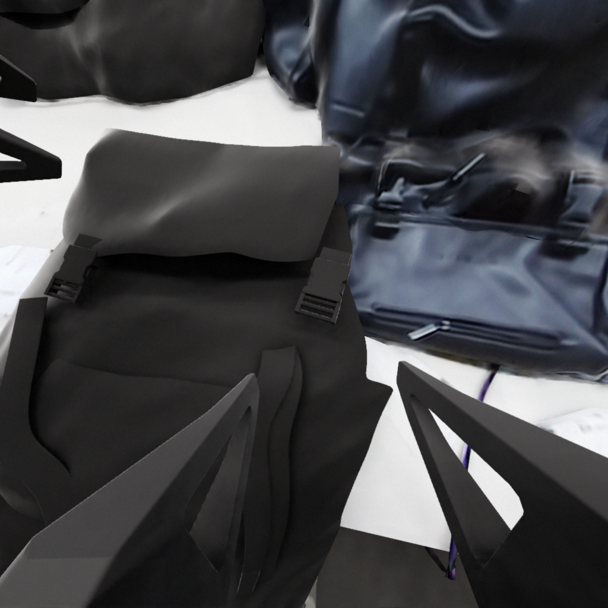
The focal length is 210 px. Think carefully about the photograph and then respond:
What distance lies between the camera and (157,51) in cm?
34.7

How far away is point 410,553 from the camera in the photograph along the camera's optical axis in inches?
30.16

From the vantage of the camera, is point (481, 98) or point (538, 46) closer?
point (538, 46)

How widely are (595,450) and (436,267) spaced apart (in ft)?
0.689

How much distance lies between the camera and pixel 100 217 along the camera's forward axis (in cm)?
21.0

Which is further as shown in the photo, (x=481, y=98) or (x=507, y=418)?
(x=481, y=98)

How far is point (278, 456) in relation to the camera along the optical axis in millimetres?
157

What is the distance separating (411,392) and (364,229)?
0.205 metres

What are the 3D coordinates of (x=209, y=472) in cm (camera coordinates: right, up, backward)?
(-6.7, -12.0, -15.3)

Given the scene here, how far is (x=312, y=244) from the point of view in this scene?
192mm

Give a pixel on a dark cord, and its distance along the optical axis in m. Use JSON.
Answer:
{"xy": [449, 572], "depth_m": 0.188}

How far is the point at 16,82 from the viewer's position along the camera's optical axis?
14.6cm

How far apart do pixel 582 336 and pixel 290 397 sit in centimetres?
27.1

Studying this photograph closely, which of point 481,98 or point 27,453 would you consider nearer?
point 27,453

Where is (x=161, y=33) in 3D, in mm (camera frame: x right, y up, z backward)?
(-225, 428, -340)

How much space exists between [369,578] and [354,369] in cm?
108.6

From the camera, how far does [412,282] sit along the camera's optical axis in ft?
0.769

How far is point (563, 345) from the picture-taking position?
198mm
